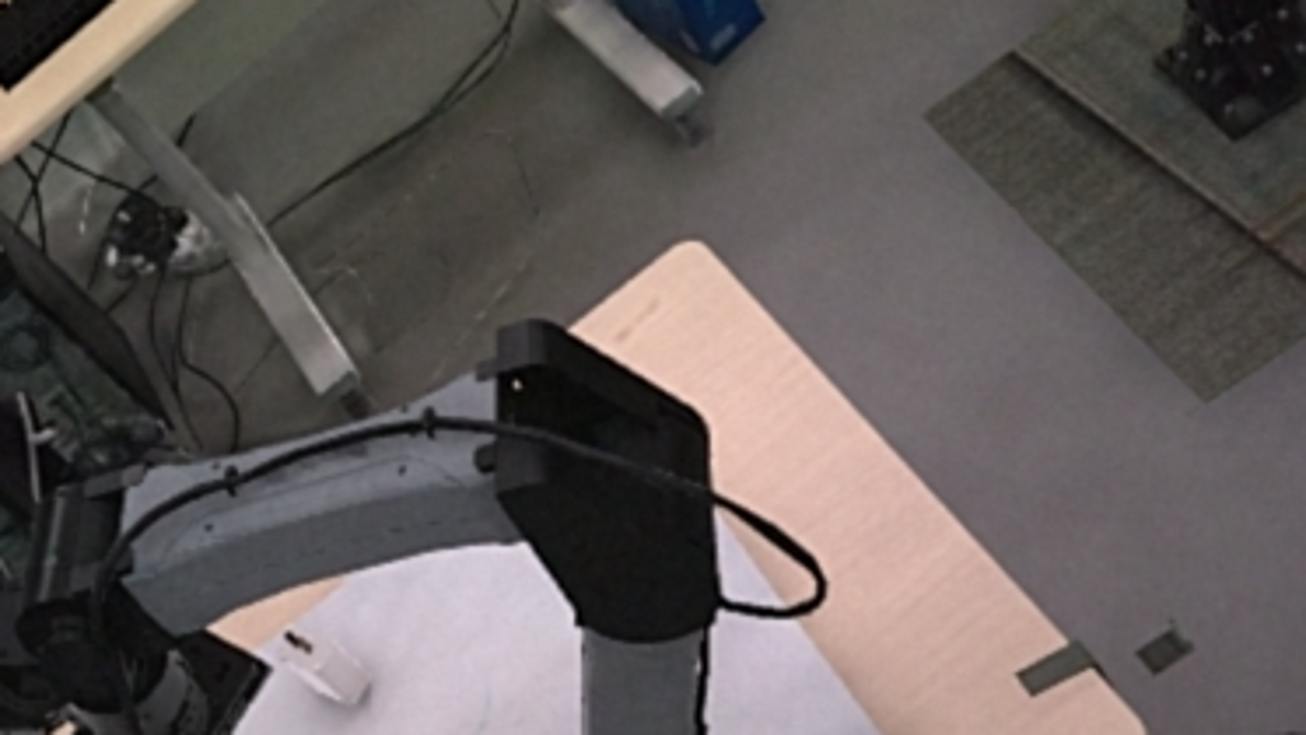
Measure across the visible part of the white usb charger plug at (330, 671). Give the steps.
Actual size ≈ 6.7 cm
Edges: (289, 630), (356, 697)
Size in the image = √((356 − 289)² + (697 − 630)²) = 95 px
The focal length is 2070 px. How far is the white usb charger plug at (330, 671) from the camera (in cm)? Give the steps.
Distance from the camera = focal length × actual size / size in the image = 2070 × 6.7 / 95 = 146.0 cm
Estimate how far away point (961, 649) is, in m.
1.243
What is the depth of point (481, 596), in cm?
145.4
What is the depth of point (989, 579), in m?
1.260
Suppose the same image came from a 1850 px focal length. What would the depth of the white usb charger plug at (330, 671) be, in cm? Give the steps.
Distance from the camera = focal length × actual size / size in the image = 1850 × 6.7 / 95 = 130.5 cm
